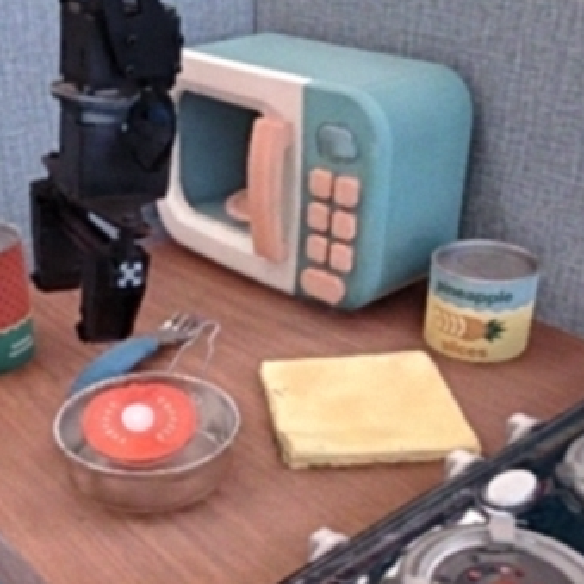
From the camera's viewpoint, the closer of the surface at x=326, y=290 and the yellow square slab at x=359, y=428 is the yellow square slab at x=359, y=428.
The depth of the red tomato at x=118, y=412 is 47.2 cm.
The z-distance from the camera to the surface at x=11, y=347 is 56.2 cm.
